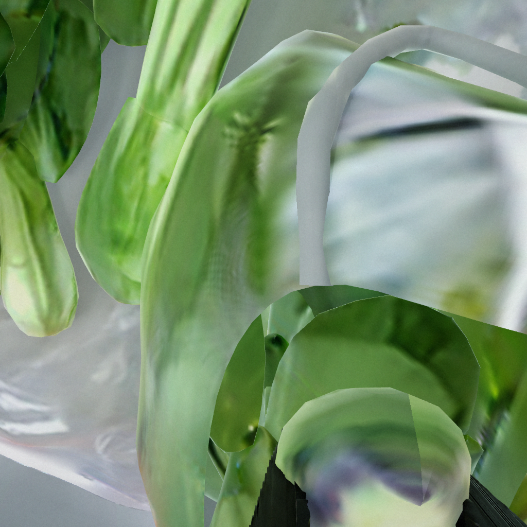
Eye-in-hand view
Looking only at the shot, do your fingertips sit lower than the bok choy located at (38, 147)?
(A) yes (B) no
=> A
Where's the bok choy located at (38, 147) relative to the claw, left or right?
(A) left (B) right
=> A
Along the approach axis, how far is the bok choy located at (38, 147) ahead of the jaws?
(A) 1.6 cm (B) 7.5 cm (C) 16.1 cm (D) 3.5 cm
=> C
